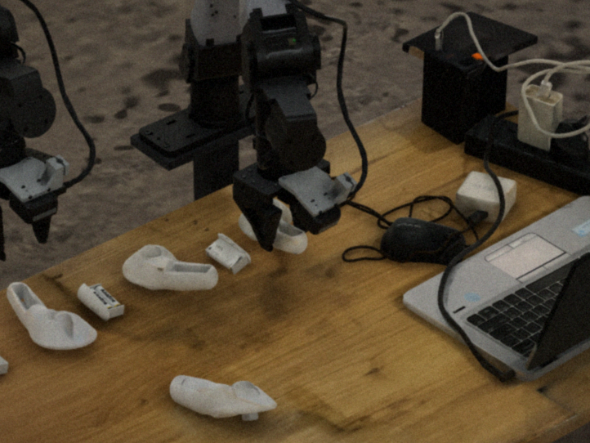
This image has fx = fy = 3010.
The camera sees the white battery pack at pixel (96, 300) at a depth of 3.49 m.
The nearer to the camera, of the point at (64, 203) and the white controller at pixel (46, 322), is the white controller at pixel (46, 322).
The z-distance from the camera to the black mouse cord at pixel (447, 213) is 3.66 m.
Along the camera's viewing axis, the point at (210, 132) is 3.79 m out.
Along the camera's viewing axis, the point at (173, 208) is 4.04 m out.
A straight line from the point at (198, 277) to the white battery pack at pixel (96, 300) would be 0.12 m long.
